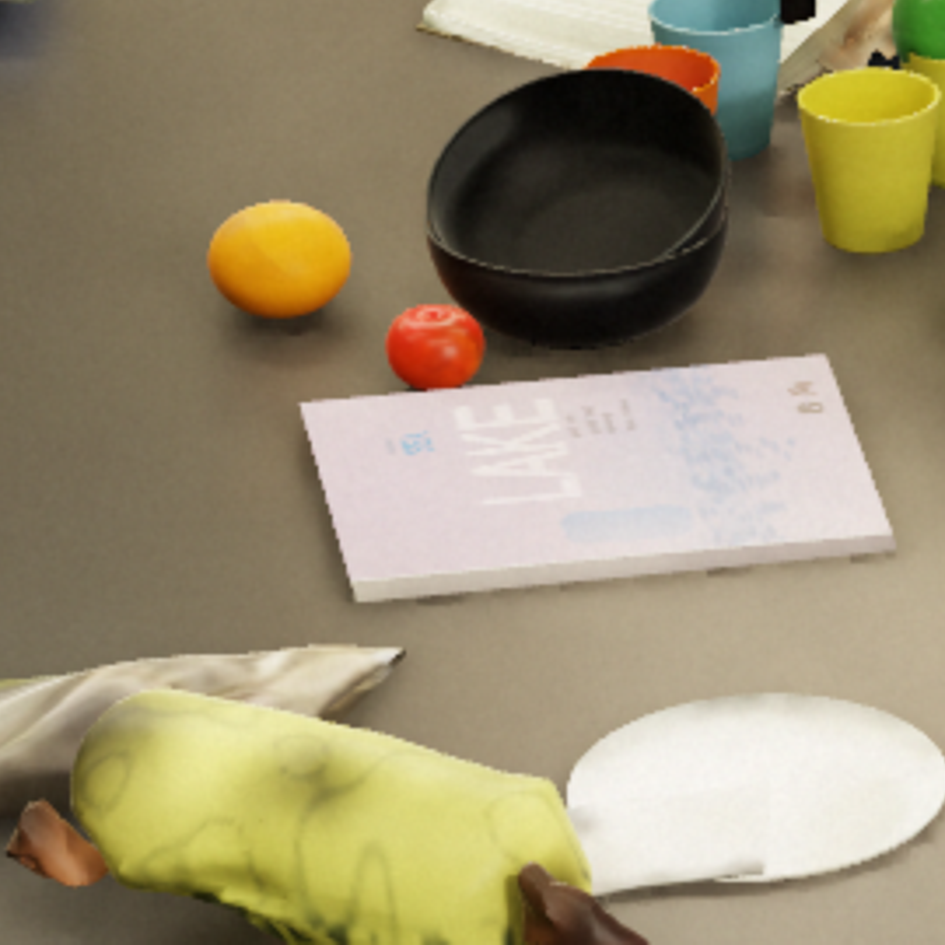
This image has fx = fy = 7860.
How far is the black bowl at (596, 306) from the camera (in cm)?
419.0
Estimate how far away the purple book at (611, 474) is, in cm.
405.5
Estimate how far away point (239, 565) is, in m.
3.981
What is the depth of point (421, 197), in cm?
440.1
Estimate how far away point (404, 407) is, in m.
4.114
